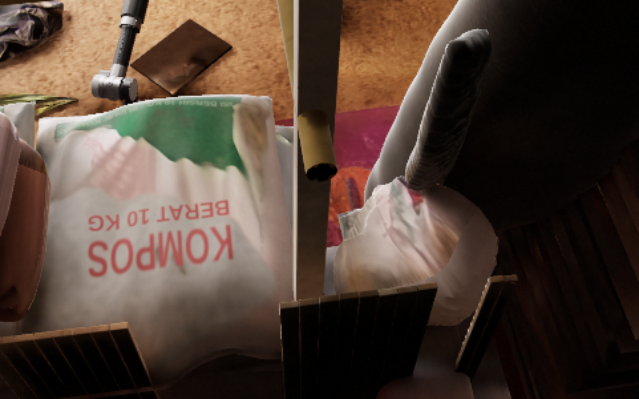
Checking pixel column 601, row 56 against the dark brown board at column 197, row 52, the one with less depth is pixel column 601, row 56.
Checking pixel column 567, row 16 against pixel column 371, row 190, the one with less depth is pixel column 567, row 16.
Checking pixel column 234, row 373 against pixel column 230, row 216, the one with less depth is pixel column 230, row 216.
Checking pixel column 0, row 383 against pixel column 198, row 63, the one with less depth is pixel column 0, row 383.
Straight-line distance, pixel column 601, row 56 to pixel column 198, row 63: 5.1 feet.
